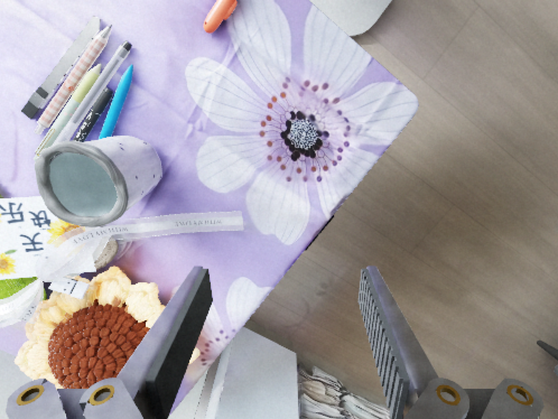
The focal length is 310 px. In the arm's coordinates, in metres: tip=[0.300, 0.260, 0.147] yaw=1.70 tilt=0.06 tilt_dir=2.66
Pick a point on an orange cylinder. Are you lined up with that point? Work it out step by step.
Orange cylinder: pixel (217, 16)
Spot straight below the gripper: (286, 177)
Error right in the image: about -0.061 m
Error up in the image: about 0.158 m
Image right, in the arm's axes = (cos(yaw), sin(yaw)) = (cos(1.70), sin(1.70)) = (-0.129, 0.992)
Image up, in the arm's axes = (-sin(yaw), cos(yaw)) = (-0.992, -0.129)
Move = error right * image right + error up * image up = -0.061 * (-0.129, 0.992) + 0.158 * (-0.992, -0.129) = (-0.149, -0.081) m
Goal = tip + move = (0.300, 0.260) + (-0.149, -0.081) = (0.151, 0.179) m
Distance to move = sqrt((-0.149)^2 + (-0.081)^2) = 0.170 m
Lined up (within 0.02 m)? 0.170 >= 0.02, so no
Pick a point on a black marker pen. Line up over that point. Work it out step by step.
Black marker pen: pixel (84, 133)
Spot straight below the gripper: (286, 177)
Error right in the image: about -0.214 m
Error up in the image: about 0.051 m
Image right, in the arm's axes = (cos(yaw), sin(yaw)) = (cos(1.70), sin(1.70)) = (-0.129, 0.992)
Image up, in the arm's axes = (-sin(yaw), cos(yaw)) = (-0.992, -0.129)
Move = error right * image right + error up * image up = -0.214 * (-0.129, 0.992) + 0.051 * (-0.992, -0.129) = (-0.023, -0.219) m
Goal = tip + move = (0.300, 0.260) + (-0.023, -0.219) = (0.277, 0.041) m
Distance to move = sqrt((-0.023)^2 + (-0.219)^2) = 0.220 m
Already lined up (within 0.02 m)? 0.220 >= 0.02, so no
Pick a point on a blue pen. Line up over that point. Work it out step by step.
Blue pen: pixel (121, 94)
Spot straight below the gripper: (286, 177)
Error right in the image: about -0.168 m
Error up in the image: about 0.090 m
Image right, in the arm's axes = (cos(yaw), sin(yaw)) = (cos(1.70), sin(1.70)) = (-0.129, 0.992)
Image up, in the arm's axes = (-sin(yaw), cos(yaw)) = (-0.992, -0.129)
Move = error right * image right + error up * image up = -0.168 * (-0.129, 0.992) + 0.090 * (-0.992, -0.129) = (-0.068, -0.178) m
Goal = tip + move = (0.300, 0.260) + (-0.068, -0.178) = (0.232, 0.082) m
Distance to move = sqrt((-0.068)^2 + (-0.178)^2) = 0.191 m
Already lined up (within 0.02 m)? 0.191 >= 0.02, so no
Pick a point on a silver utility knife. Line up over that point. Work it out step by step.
Silver utility knife: pixel (54, 78)
Spot straight below the gripper: (286, 177)
Error right in the image: about -0.233 m
Error up in the image: about 0.105 m
Image right, in the arm's axes = (cos(yaw), sin(yaw)) = (cos(1.70), sin(1.70)) = (-0.129, 0.992)
Image up, in the arm's axes = (-sin(yaw), cos(yaw)) = (-0.992, -0.129)
Move = error right * image right + error up * image up = -0.233 * (-0.129, 0.992) + 0.105 * (-0.992, -0.129) = (-0.074, -0.245) m
Goal = tip + move = (0.300, 0.260) + (-0.074, -0.245) = (0.226, 0.015) m
Distance to move = sqrt((-0.074)^2 + (-0.245)^2) = 0.256 m
Already lined up (within 0.02 m)? 0.256 >= 0.02, so no
